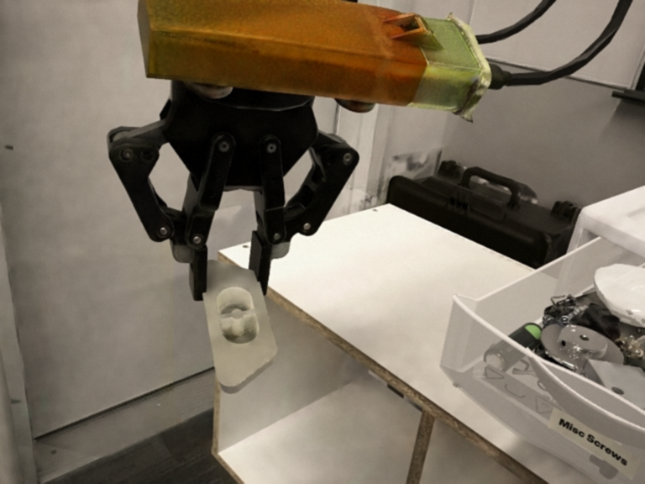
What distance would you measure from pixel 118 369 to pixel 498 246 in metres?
1.005

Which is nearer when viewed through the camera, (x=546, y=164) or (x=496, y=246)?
(x=496, y=246)

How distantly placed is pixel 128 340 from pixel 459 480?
1084 mm

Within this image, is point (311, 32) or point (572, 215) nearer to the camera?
point (311, 32)

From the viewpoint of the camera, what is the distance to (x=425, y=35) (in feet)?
0.730

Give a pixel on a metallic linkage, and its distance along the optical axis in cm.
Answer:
(564, 306), 35.3 cm

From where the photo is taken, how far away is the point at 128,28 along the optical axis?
1137 millimetres

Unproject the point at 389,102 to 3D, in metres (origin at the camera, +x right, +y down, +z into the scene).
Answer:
(0.027, -0.056, 0.228)

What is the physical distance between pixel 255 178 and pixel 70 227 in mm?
1037

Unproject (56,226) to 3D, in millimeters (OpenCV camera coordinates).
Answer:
(-559, -33, 1202)

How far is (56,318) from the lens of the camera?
1288 mm

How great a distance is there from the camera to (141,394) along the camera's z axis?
154.5 centimetres

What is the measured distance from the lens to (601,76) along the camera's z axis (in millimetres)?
1375

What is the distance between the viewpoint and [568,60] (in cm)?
142.8

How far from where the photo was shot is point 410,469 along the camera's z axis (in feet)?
1.609

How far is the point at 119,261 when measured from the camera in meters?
1.335

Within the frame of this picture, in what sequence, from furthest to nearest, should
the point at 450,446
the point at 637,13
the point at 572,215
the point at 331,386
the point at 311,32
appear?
the point at 572,215
the point at 637,13
the point at 331,386
the point at 450,446
the point at 311,32

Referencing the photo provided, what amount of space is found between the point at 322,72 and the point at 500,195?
148.3cm
